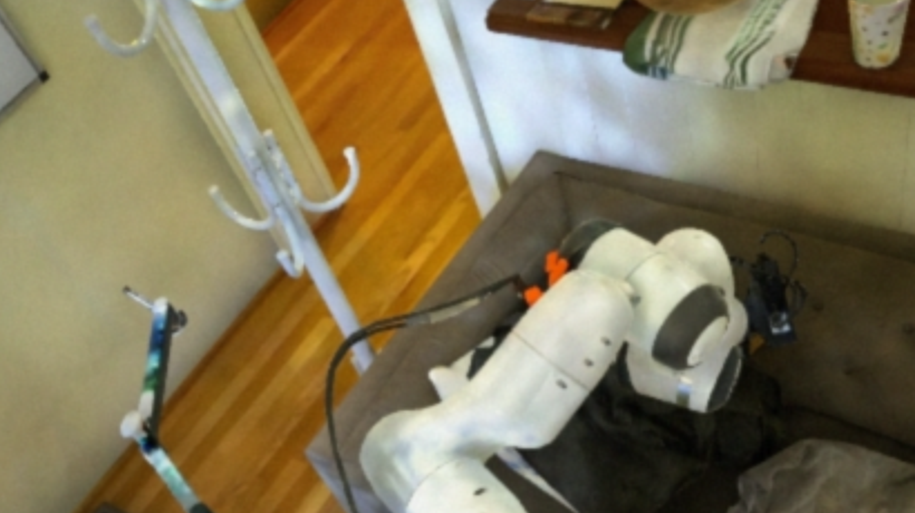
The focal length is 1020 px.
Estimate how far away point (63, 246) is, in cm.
249.6
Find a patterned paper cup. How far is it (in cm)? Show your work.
Location: (882, 25)
Edges: (850, 20), (906, 20)
Apparent size = 906 − 850 = 56 px
True size ≈ 7.4 cm
Distance = focal length × true size ÷ apparent size = 1020 × 7.4 ÷ 56 = 134.8 cm
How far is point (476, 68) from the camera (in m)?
2.026
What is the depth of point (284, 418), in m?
2.769
